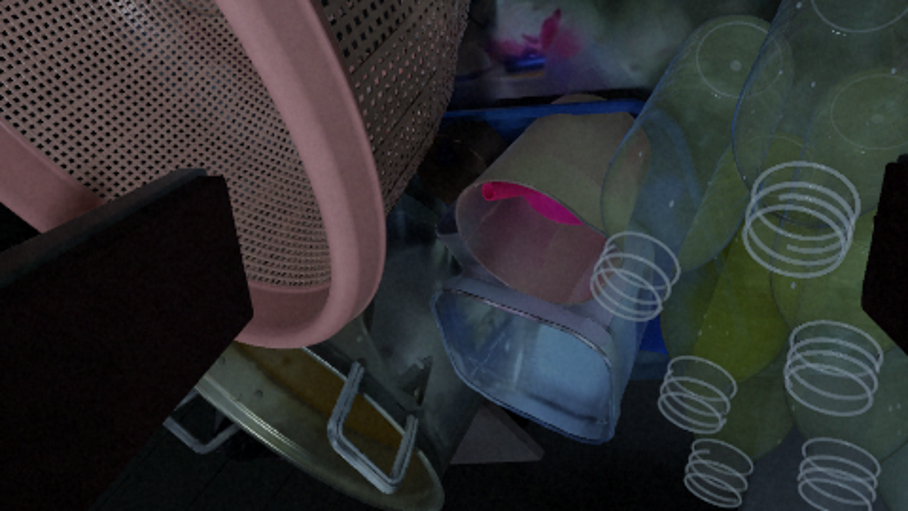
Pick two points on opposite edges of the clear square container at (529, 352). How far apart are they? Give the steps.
Real size ≈ 14.4 cm
Opposite edges: (437, 325), (627, 382)
Size in the image = sqrt((627 - 437)^2 + (382 - 325)^2) = 198 px
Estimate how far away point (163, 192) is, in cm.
7.3
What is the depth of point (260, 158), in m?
0.475
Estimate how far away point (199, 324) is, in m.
0.074
